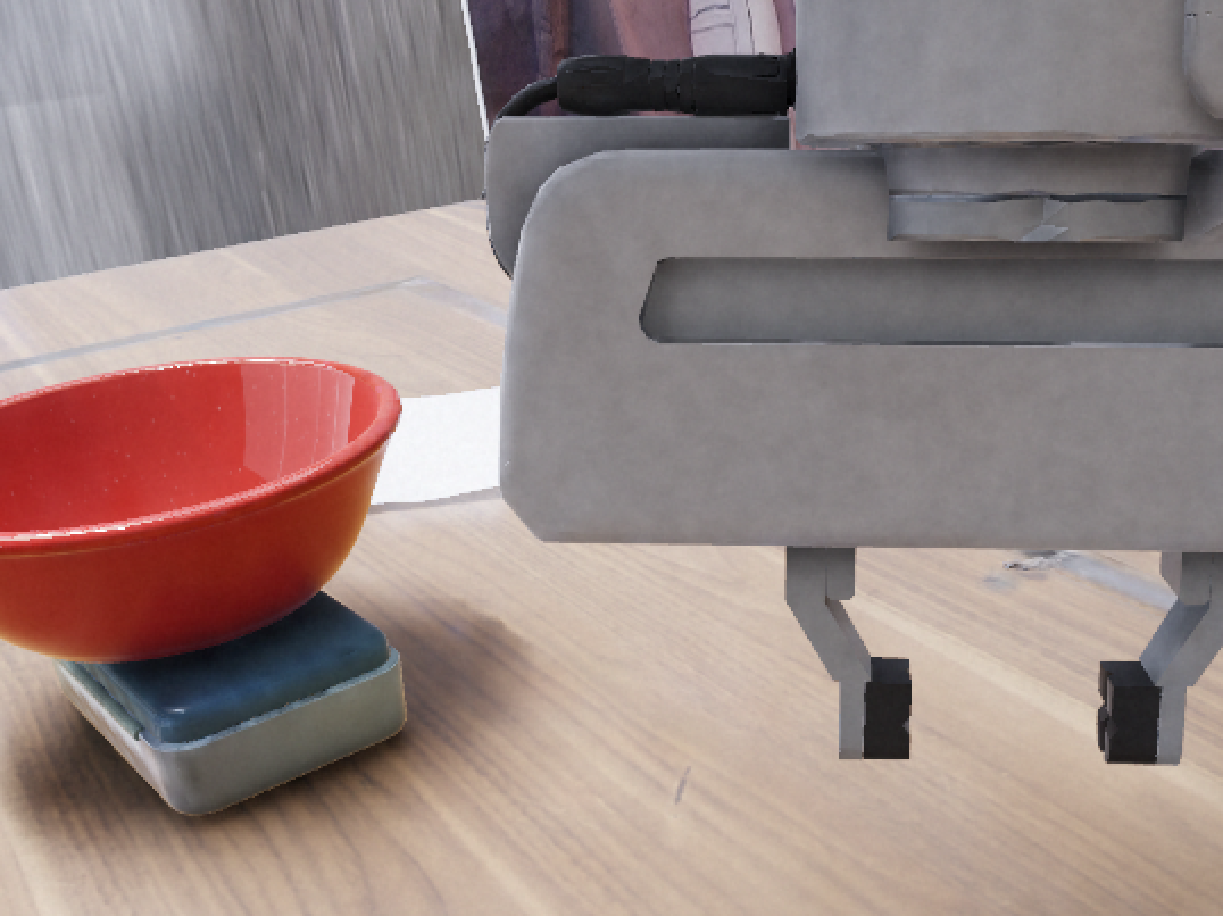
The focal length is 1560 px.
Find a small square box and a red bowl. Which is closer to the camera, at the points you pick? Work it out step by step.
Small square box: at (219, 698), depth ≈ 46.0 cm
Red bowl: at (178, 464), depth ≈ 57.2 cm
Compare the depths: 46.0 < 57.2
Closer to the camera: small square box
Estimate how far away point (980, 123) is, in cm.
25.3
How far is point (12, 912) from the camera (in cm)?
43.1
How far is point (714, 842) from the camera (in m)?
0.439
